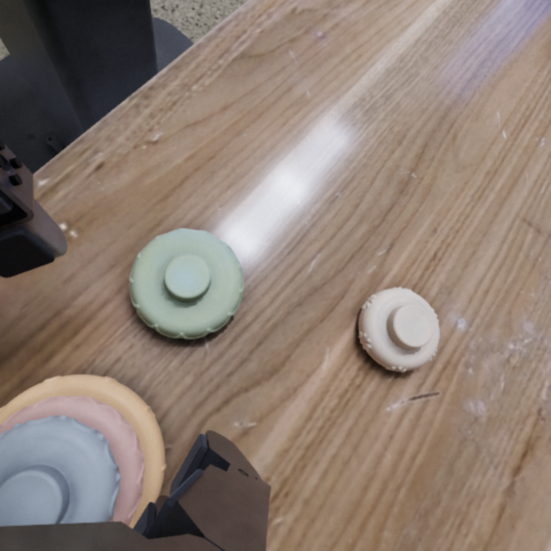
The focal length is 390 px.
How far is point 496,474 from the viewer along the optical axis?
24.9 centimetres

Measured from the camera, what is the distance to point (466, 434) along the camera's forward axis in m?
0.251

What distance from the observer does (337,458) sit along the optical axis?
0.231m

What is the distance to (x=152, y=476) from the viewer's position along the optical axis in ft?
0.638

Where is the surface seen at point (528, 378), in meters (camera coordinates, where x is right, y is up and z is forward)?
(0.170, -0.070, 0.268)

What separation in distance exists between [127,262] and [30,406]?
0.091m

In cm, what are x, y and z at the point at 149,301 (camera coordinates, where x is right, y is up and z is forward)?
(-7.0, -1.5, 21.3)

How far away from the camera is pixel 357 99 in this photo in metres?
0.295

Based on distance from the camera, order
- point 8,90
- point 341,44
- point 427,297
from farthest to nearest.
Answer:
point 8,90 > point 341,44 > point 427,297

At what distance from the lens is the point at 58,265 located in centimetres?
22.4

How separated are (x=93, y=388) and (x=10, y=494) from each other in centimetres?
6.0

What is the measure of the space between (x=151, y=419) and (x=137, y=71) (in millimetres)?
475

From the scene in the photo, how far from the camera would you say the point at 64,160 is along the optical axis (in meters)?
0.239

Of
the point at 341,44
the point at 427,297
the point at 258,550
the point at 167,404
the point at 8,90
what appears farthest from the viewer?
the point at 8,90

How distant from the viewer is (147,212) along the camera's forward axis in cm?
24.2

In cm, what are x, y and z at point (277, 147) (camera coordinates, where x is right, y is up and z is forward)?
(0.1, 9.1, 27.2)

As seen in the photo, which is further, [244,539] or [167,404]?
[167,404]

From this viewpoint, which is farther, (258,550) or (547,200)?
(547,200)

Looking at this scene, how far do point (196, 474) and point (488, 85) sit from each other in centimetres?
36.5

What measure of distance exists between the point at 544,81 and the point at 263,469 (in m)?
0.386

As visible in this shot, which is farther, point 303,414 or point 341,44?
point 341,44

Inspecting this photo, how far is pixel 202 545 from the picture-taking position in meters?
0.069

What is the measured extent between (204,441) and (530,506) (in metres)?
0.231
